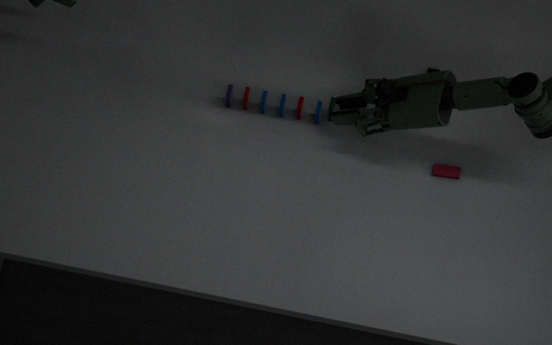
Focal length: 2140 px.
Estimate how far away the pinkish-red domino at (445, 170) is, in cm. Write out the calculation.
True span ~ 4.5 cm
Edges: (433, 169), (460, 173)
Span in pixels = sqrt((460 - 433)**2 + (173 - 169)**2) = 27 px
Distance = focal length * true span / span in pixels = 2140 * 4.5 / 27 = 356.7 cm
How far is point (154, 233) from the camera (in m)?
3.488
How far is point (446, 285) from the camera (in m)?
3.459
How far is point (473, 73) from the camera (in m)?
3.647
